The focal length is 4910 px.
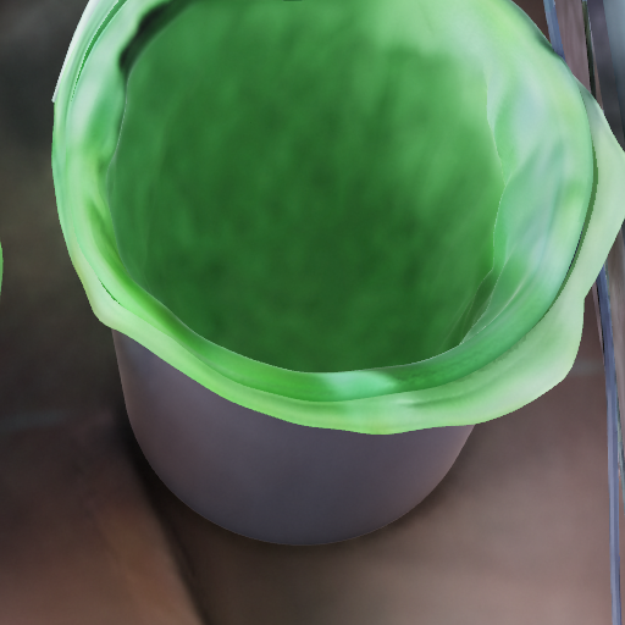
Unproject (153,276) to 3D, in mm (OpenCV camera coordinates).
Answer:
(-88, -20, 2707)

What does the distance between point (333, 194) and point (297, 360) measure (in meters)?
0.095

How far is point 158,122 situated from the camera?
2.598 meters

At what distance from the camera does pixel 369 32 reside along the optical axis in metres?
2.588

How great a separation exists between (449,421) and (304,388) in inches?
2.94

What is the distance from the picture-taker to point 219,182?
2.724 m

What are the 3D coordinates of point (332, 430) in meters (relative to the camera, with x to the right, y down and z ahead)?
(0.010, 0.060, 2.510)

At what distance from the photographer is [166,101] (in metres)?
2.598

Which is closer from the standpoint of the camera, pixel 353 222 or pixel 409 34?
pixel 409 34

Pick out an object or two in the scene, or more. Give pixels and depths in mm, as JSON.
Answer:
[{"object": "green lined bucket", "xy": [276, 213], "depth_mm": 2759}]

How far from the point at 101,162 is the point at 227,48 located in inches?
5.68

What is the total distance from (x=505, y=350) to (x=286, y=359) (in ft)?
1.018

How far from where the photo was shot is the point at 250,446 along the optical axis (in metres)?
2.561

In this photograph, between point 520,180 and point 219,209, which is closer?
point 520,180

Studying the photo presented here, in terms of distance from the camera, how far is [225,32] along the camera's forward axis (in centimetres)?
258.4

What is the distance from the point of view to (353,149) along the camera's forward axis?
270.9cm

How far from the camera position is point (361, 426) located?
8.030ft
